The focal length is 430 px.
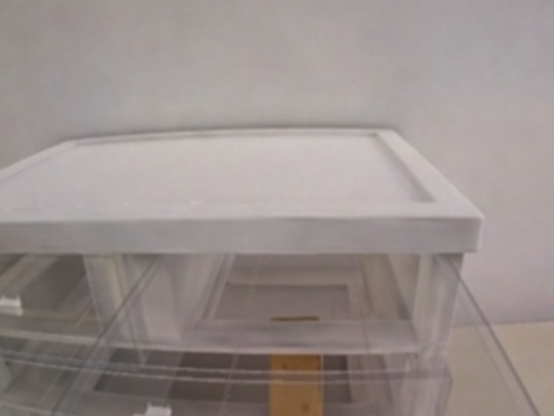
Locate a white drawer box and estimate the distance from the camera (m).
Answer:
(259, 329), 0.235 m

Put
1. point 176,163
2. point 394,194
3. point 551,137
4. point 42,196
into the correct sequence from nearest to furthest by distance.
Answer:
point 394,194 < point 42,196 < point 176,163 < point 551,137

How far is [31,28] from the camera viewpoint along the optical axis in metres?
0.403

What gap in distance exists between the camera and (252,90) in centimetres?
41.4

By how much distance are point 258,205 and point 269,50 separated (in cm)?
24.9

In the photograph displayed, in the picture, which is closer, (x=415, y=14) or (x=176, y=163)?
(x=176, y=163)

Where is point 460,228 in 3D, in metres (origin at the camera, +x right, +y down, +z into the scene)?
(0.082, 0.009, 0.183)

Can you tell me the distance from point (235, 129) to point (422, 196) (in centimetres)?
25.2

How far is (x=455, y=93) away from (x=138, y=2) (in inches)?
12.95

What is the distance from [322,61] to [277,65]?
0.142 feet

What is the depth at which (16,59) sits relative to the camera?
416 millimetres

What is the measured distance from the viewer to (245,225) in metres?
0.190

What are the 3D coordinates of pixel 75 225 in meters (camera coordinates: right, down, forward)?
(-0.099, 0.007, 0.197)

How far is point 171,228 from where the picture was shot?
193 mm

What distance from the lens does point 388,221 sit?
7.26 inches

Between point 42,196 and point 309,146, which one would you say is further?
point 309,146

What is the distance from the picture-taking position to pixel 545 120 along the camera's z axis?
1.296ft

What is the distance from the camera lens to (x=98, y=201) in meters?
0.231
